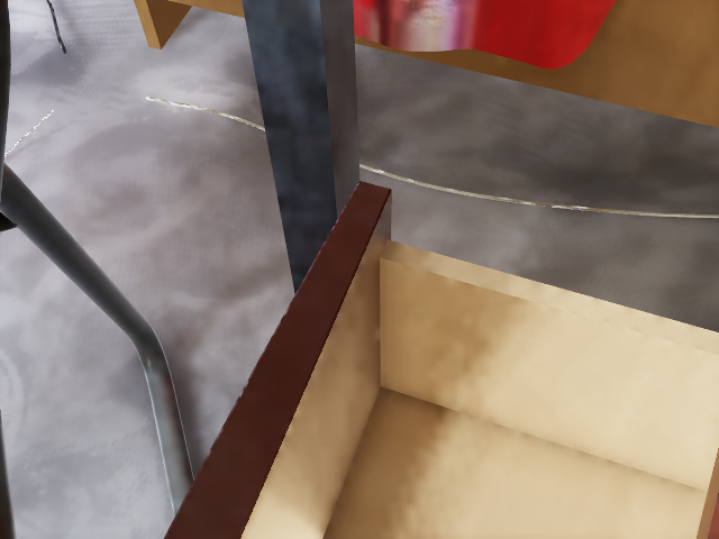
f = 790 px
1. Does the black chair at (17, 202) fall at a range of less than 90 cm from the camera? Return JSON.
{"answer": true}
2. Does the spot at (11, 203) fall at a range of less than 65 cm from the camera? Return JSON.
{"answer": true}
3. Does the spot at (422, 347) fall at a range of less than 98 cm from the camera? Return JSON.
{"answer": true}
4. Does the spot at (9, 222) fall at a range of less than 30 cm from the camera? Return JSON.
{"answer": false}
5. Does the spot at (566, 465) fall at a range of less than 30 cm from the camera? Return JSON.
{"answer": false}
6. Does the spot at (484, 505) fall at a range of less than 20 cm from the camera? Return JSON.
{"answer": false}
